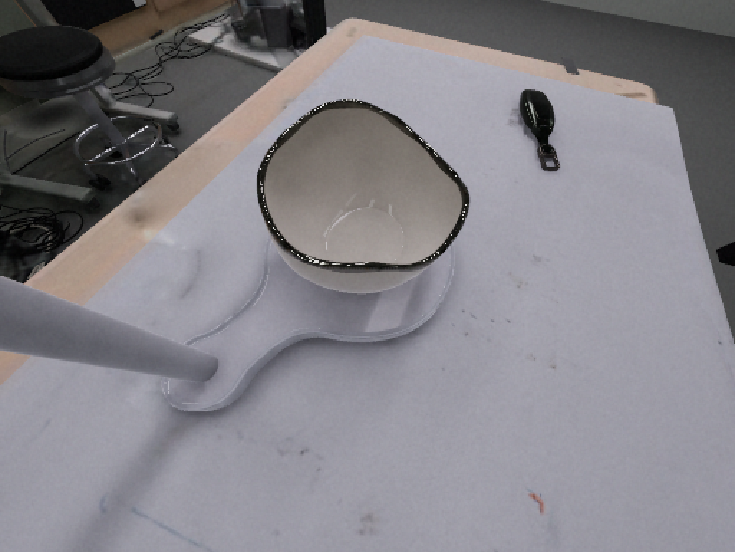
Now determine: the surface at [148, 350] or the cream bowl at [333, 168], which is farther from the camera? Tell me briefly.

My answer is the cream bowl at [333, 168].

Next, the distance between the surface at [345, 252] and the surface at [148, 350]. No need to be exact. Tell me briefly.

14 cm

What is the direct line distance between the stool at [50, 71] and the cream bowl at [333, 168]? No need to be exact. Tell me briefly.

Roughly 121 cm in a straight line.

Estimate how far from the lens the surface at [405, 269] is. No need to be exact. Tell me briefly.

I'd estimate 14 cm.

The dark car key fob at [544, 121] and the stool at [50, 71]: which is further from the camera? Tell me briefly.

The stool is further away.

What is the distance between the surface at [112, 132] and the dark car key fob at [544, 121], measured point to point? No need to be exact. Tell me briefly.

164 cm or so.

Estimate how far from the lens the surface at [345, 252] is. No need to be exact. Tell me briefly.

Approximately 22 cm.

Tell me whether the surface at [272, 151] is closer to the camera than the surface at [112, 132]. Answer yes or no.

Yes

